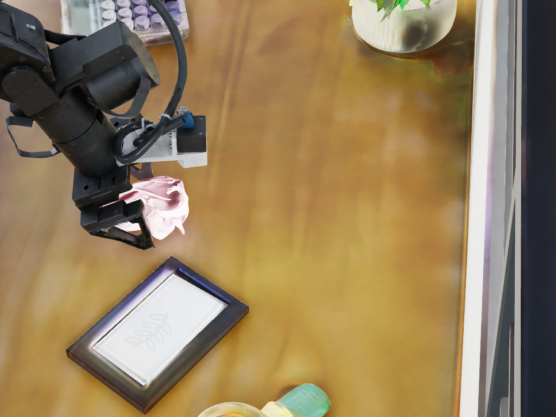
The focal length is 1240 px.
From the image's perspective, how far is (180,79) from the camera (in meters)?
1.24

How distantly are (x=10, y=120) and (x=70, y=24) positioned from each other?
0.37 metres

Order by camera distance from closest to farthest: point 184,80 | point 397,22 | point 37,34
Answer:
1. point 37,34
2. point 184,80
3. point 397,22

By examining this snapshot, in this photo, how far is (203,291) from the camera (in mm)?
1269

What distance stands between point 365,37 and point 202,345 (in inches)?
18.94

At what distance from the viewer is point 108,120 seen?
1243 mm

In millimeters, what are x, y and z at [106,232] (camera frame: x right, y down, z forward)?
(-174, 25, 1261)

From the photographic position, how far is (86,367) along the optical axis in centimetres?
121.8

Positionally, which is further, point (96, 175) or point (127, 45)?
point (96, 175)

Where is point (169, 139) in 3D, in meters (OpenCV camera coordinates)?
(-0.110, -0.070, 1.252)

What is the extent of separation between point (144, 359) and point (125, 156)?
200mm

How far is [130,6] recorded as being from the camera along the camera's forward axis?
5.112ft

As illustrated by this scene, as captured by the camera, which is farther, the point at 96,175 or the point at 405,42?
the point at 405,42

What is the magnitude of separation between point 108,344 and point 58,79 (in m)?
0.27

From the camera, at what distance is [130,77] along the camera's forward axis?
117.6cm

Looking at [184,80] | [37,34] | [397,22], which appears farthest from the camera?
[397,22]

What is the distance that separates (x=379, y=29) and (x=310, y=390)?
508 mm

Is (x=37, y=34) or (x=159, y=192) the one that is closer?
(x=37, y=34)

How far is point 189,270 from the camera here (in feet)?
4.22

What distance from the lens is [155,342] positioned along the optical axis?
4.035ft

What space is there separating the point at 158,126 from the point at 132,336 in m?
0.21

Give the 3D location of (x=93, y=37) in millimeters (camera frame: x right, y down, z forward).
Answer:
(-175, -162, 1179)

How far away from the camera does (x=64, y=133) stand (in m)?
1.21
